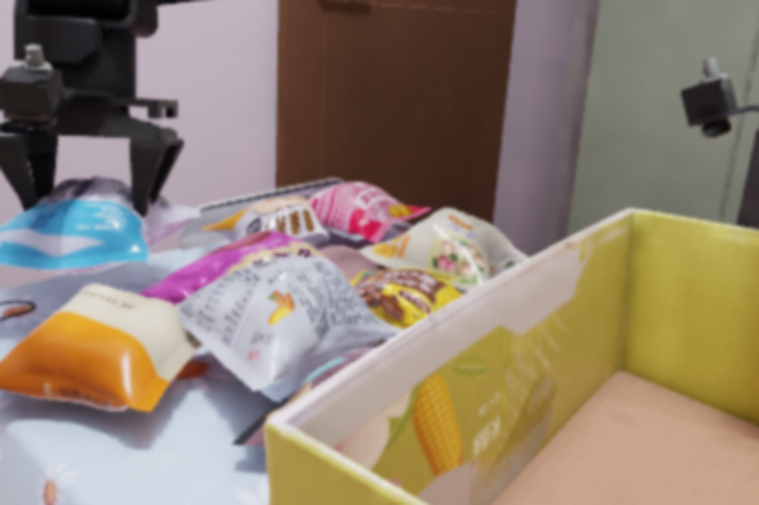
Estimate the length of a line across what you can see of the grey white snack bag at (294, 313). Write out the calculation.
Actual span ~ 8.6 cm
Opposite edges: (218, 357), (349, 283)
Span in pixels = sqrt((349 - 218)**2 + (357 - 283)**2) = 150 px
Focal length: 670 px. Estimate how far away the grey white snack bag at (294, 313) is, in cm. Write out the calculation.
Depth = focal length * actual span / span in pixels = 670 * 8.6 / 150 = 38.4 cm
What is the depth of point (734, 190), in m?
1.64
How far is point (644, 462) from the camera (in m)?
0.37
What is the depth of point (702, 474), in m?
0.37
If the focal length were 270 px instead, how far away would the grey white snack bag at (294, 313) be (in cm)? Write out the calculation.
Depth = focal length * actual span / span in pixels = 270 * 8.6 / 150 = 15.5 cm
